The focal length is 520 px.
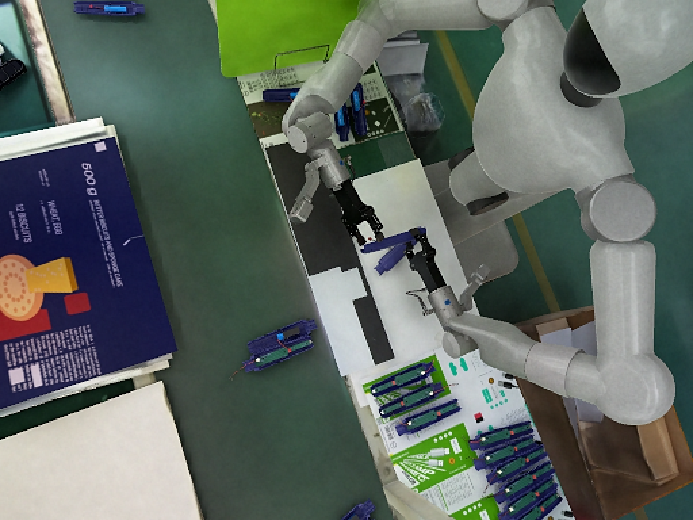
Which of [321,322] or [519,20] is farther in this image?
[321,322]

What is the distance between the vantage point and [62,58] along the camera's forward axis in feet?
4.236

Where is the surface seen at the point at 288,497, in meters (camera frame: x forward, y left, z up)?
(1.167, 0.129, -0.531)

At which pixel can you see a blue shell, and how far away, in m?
[496, 475], 1.228 m

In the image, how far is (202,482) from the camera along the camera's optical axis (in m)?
1.143

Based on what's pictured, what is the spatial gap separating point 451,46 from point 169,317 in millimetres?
1849

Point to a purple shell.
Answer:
(401, 236)

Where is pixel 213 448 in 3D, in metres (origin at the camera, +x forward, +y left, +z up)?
(1.161, 0.297, -0.420)

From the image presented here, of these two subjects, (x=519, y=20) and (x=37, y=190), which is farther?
(x=37, y=190)

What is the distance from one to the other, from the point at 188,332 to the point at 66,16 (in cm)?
85.8

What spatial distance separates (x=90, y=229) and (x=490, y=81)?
0.909 m

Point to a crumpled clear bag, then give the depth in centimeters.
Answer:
(428, 113), 211.7 centimeters

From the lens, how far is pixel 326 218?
131.3 centimetres

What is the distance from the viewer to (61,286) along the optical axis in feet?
3.730

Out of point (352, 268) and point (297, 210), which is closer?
point (297, 210)

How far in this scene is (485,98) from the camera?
3.292ft

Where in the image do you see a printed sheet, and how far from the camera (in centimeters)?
(431, 470), 122.5 centimeters

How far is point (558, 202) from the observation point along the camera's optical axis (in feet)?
7.609

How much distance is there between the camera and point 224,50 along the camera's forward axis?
4.020ft

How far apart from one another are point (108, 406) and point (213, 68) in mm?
862

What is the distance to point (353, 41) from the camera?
108.0 centimetres
